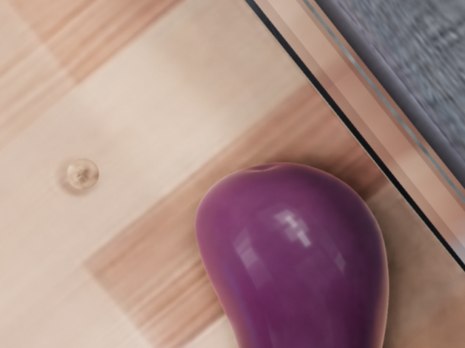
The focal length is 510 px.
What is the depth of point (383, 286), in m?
0.099
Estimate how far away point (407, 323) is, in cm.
11.8
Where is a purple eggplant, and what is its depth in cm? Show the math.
Location: (280, 233)
Edges: (235, 338), (387, 313)
Size in the image = √((387 - 235)² + (338 - 313)²) = 154 px
True size ≈ 3.0 cm
Depth = focal length × true size / size in the image = 510 × 3.0 / 154 = 9.9 cm
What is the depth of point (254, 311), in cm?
9.4
